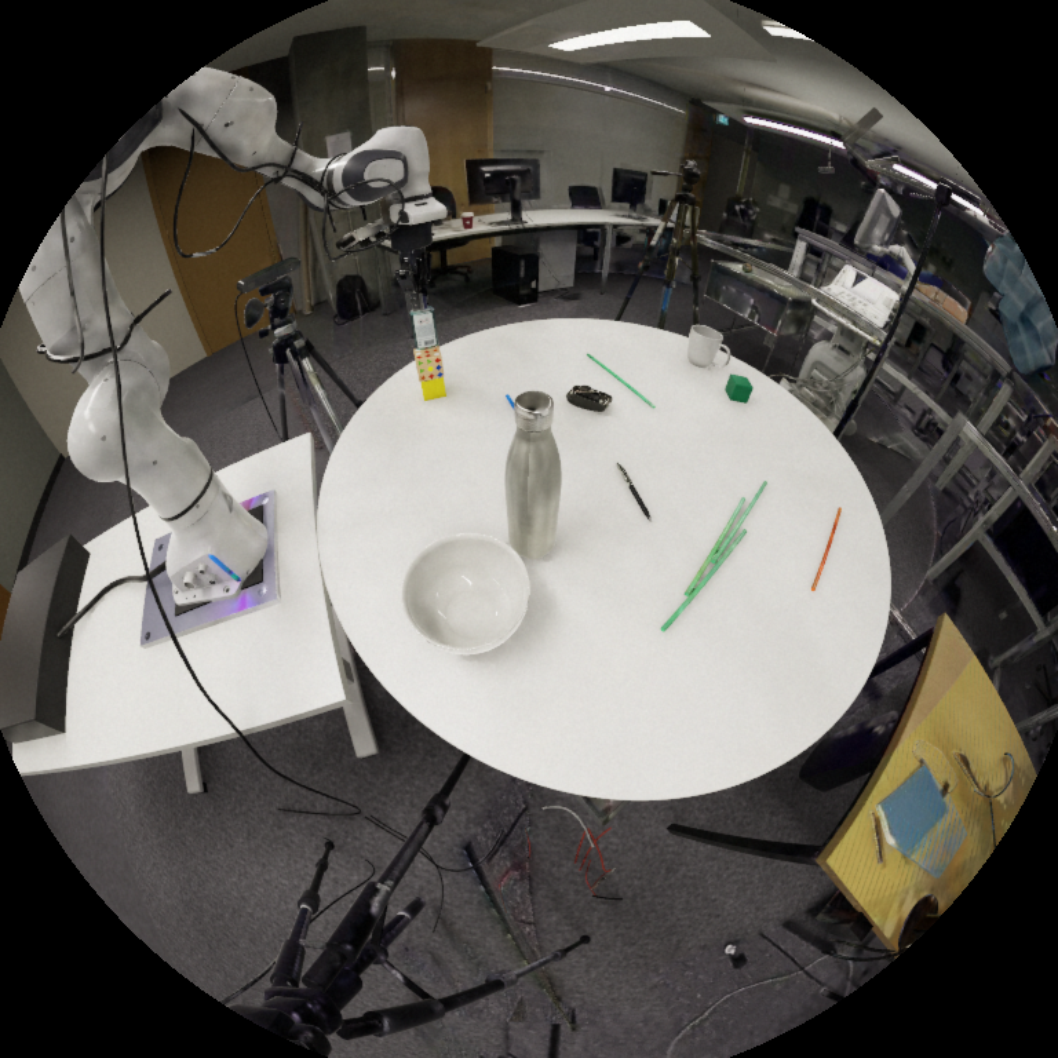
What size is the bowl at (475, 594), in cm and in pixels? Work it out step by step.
Real size ~ 15.2 cm
Opposite edges: (401, 593), (530, 593)
Apparent size = 530 - 401 = 129 px
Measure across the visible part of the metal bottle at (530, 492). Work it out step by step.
Real size ~ 6.4 cm
Opposite edges: (505, 492), (560, 492)
Apparent size = 560 - 505 = 55 px
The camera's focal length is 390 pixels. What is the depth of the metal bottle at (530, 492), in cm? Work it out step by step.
Distance from the camera = focal length * real size / apparent size = 390 * 6.4 / 55 = 45.4 cm
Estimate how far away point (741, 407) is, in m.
0.815
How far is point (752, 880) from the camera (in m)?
0.710
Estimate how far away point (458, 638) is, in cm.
47.3
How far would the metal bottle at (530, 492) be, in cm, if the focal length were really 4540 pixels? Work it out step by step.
Distance from the camera = focal length * real size / apparent size = 4540 * 6.4 / 55 = 528.3 cm
